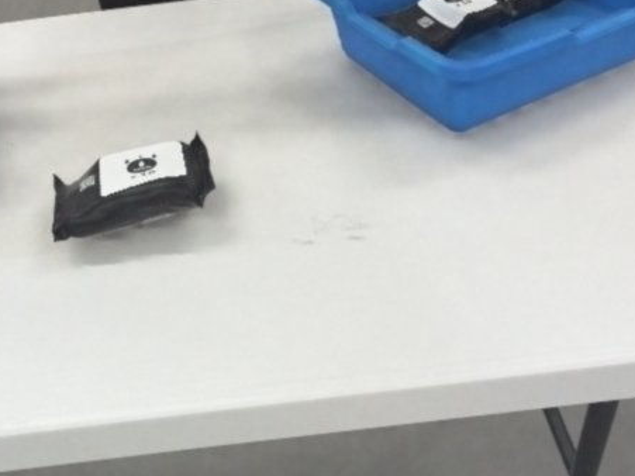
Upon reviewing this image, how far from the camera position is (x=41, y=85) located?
0.760m

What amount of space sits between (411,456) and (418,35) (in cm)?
78.0

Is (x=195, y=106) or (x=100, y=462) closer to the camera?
(x=195, y=106)

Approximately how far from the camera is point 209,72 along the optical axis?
755mm

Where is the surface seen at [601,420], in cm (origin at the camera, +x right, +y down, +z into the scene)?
(26.1, 16.8, 69.4)

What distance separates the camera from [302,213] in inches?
22.64

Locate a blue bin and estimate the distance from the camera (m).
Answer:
(534, 59), 0.612 m

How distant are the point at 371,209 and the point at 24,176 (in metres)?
0.306

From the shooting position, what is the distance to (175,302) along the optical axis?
51.2 cm

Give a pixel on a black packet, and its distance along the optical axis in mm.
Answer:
(137,172), 554 mm

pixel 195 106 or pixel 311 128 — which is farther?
pixel 195 106

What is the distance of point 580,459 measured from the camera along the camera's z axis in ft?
2.438

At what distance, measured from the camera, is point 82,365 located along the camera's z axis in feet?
1.554

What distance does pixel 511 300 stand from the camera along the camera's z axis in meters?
0.494

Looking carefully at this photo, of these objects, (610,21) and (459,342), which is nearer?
(459,342)

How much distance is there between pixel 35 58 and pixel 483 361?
1.993 feet

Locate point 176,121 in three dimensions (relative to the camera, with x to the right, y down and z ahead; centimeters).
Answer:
(-13.2, -10.9, 68.8)

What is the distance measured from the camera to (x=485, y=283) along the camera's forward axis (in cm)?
50.7

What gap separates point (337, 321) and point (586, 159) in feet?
0.854
